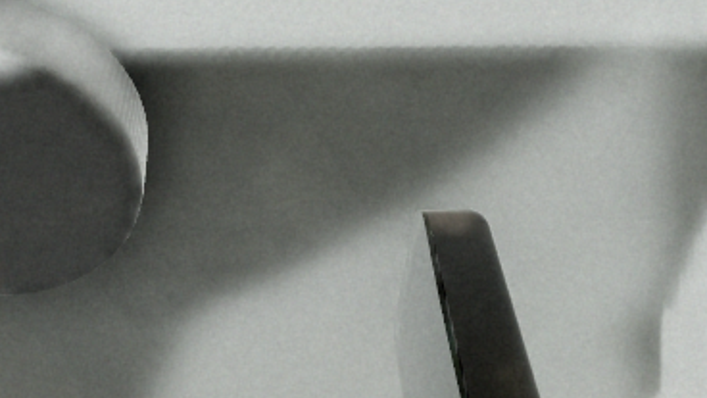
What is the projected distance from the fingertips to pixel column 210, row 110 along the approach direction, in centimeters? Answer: 1.8 centimeters.
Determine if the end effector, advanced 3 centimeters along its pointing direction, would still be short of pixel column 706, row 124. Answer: No.
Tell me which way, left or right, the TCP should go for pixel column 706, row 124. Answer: Right.
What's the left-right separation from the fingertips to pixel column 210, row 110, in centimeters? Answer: Right 1.5 centimeters.
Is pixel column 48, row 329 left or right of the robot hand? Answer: Left.
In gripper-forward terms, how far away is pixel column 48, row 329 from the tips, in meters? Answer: 0.017 meters.
